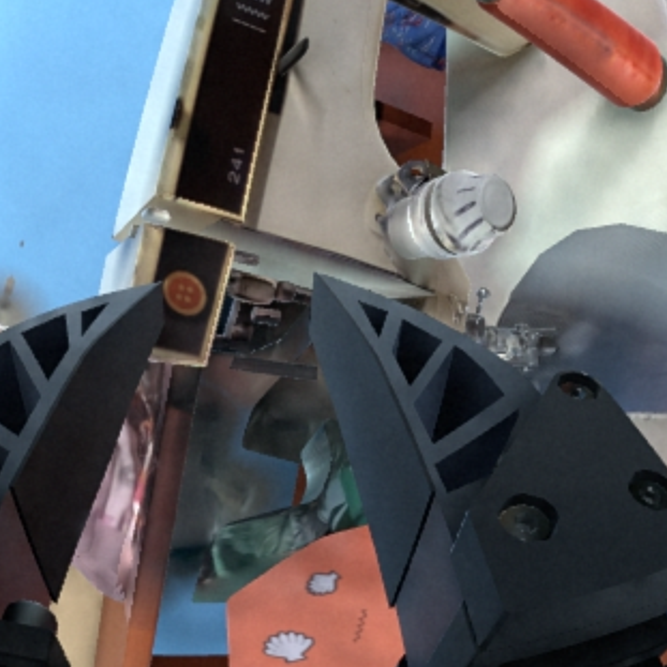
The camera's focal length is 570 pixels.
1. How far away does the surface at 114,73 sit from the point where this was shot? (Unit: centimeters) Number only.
57
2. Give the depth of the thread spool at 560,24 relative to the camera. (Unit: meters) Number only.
0.18
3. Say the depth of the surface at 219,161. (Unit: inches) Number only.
6
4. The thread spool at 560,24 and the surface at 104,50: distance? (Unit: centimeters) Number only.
56
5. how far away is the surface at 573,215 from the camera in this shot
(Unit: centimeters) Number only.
26
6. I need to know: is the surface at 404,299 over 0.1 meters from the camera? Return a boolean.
true
